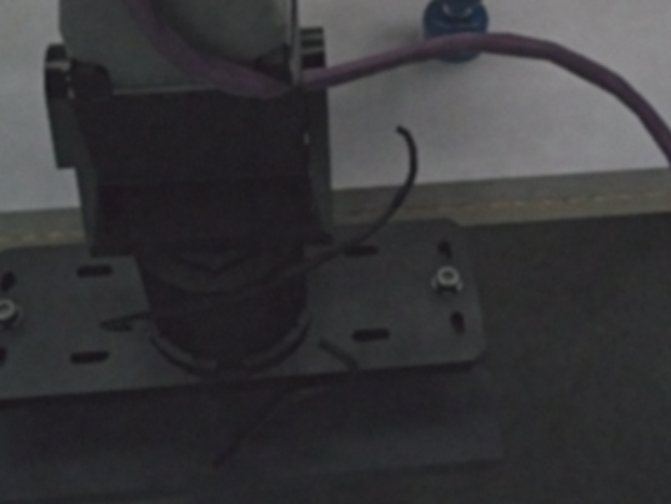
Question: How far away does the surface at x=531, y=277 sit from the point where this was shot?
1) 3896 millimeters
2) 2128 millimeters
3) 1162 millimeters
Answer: 3

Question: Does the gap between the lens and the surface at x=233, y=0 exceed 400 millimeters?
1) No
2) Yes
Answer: 1

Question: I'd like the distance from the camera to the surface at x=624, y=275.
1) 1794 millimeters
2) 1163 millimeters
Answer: 2

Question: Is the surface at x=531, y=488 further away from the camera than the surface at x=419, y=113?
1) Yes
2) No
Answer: 1

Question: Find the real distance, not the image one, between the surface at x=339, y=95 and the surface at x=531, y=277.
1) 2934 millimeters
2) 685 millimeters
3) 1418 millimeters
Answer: 2

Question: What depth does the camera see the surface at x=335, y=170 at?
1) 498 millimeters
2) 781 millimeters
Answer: 1

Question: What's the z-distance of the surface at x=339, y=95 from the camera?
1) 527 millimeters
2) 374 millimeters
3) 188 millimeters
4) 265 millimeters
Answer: 1

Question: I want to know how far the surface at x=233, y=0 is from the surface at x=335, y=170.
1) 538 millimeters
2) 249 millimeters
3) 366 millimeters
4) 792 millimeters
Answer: 2

